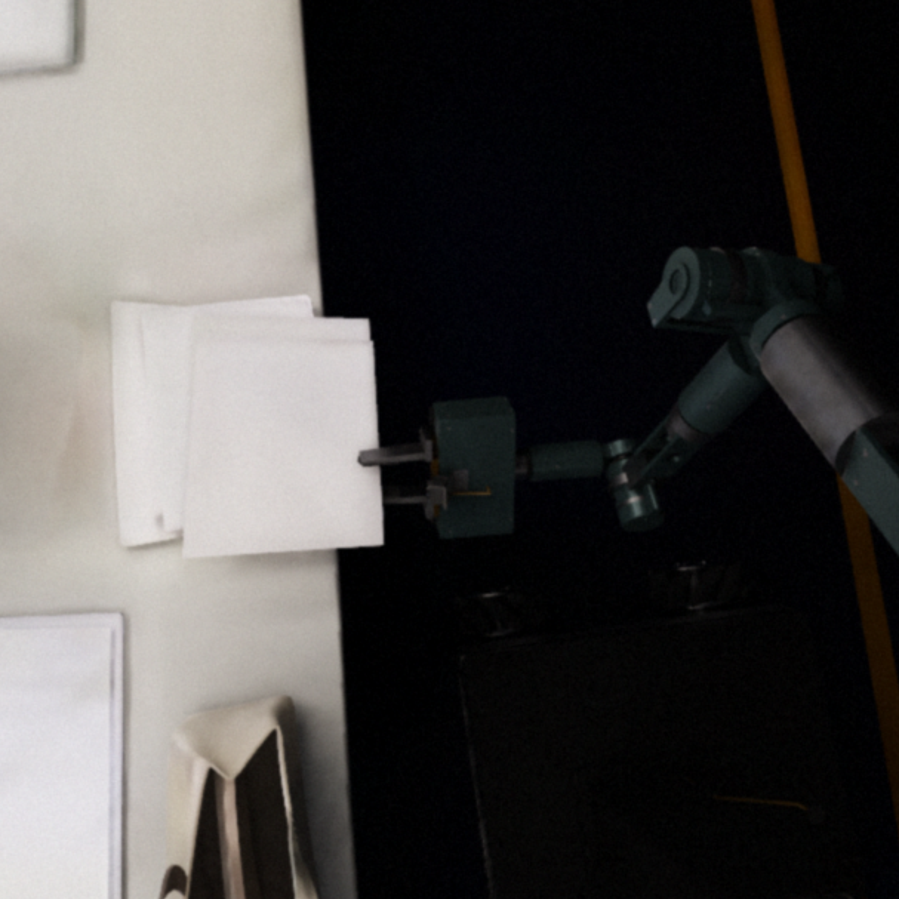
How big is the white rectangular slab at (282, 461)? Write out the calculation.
True span ≈ 23.9 cm
Endpoints: (282, 336), (282, 552)
Span in the image = 552 − 336 = 216 px
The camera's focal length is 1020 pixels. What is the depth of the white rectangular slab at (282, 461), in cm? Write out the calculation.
Depth = focal length × true span ÷ span in the image = 1020 × 23.9 ÷ 216 = 112.9 cm
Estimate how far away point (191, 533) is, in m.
1.108
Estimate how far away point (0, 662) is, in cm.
112.6
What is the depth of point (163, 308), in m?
1.208
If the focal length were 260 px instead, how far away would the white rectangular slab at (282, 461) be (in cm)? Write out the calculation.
Depth = focal length × true span ÷ span in the image = 260 × 23.9 ÷ 216 = 28.8 cm
